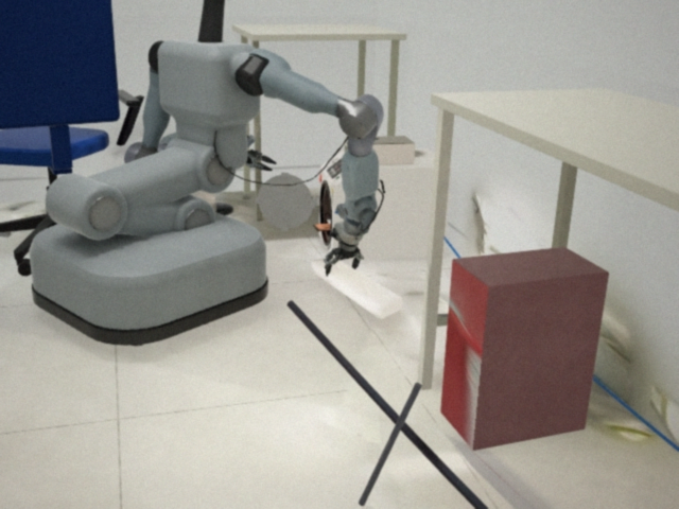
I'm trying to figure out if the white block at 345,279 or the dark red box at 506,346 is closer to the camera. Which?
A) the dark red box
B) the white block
A) the dark red box
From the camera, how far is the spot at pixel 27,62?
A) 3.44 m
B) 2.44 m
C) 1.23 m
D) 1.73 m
B) 2.44 m
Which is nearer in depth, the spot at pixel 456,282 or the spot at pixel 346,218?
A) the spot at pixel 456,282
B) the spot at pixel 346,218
A) the spot at pixel 456,282
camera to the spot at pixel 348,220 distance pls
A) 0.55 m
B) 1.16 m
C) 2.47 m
C) 2.47 m
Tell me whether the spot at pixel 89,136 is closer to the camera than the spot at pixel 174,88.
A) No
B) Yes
A) No
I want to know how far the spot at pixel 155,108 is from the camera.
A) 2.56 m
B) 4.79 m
A) 2.56 m
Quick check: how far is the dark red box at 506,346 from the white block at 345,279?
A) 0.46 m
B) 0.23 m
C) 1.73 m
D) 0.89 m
D) 0.89 m
